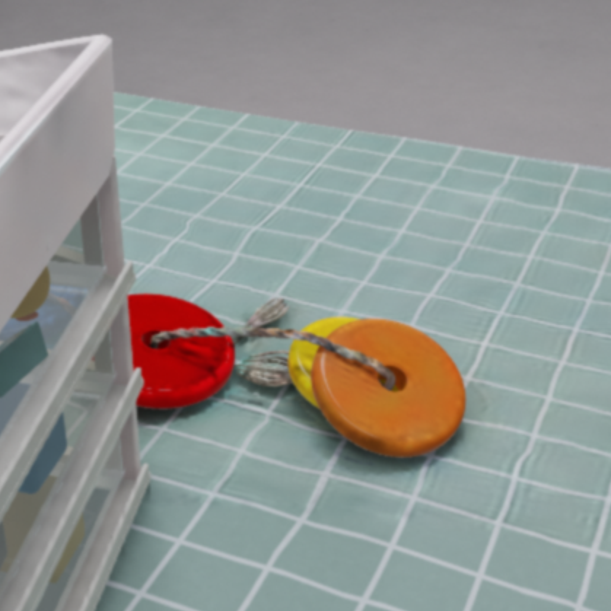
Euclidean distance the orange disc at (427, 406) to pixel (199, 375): 5.2 inches.
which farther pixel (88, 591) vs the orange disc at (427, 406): The orange disc at (427, 406).
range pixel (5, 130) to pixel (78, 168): 2.6 inches.
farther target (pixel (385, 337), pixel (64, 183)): Pixel (385, 337).
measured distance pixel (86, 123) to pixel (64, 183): 1.2 inches.
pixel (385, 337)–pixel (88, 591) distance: 8.9 inches.
